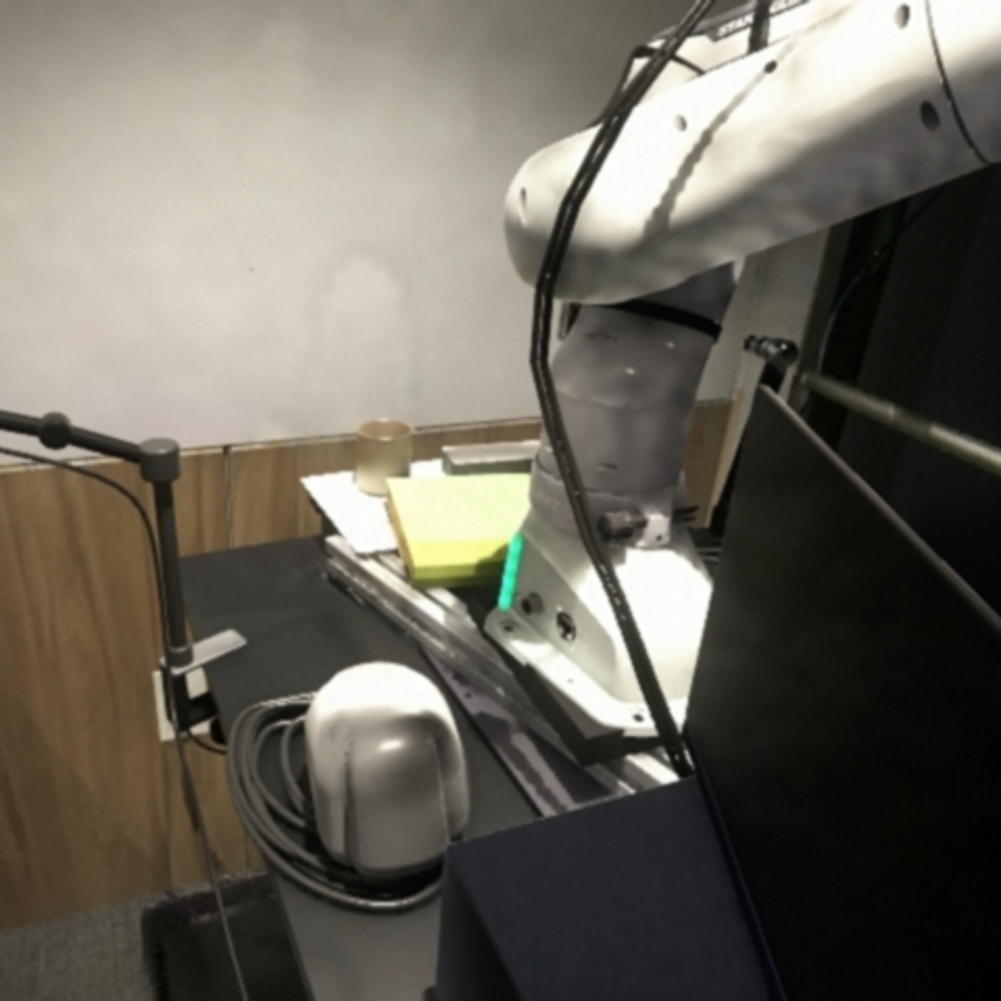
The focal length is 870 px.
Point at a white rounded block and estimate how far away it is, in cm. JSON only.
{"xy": [376, 820], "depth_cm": 52.6}
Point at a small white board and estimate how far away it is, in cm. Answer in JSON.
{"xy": [330, 493], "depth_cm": 97.1}
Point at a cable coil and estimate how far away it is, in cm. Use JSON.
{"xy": [242, 774], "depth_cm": 63.7}
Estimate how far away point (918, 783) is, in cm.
27.6
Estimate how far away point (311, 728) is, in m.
0.594
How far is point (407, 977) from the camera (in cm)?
51.5
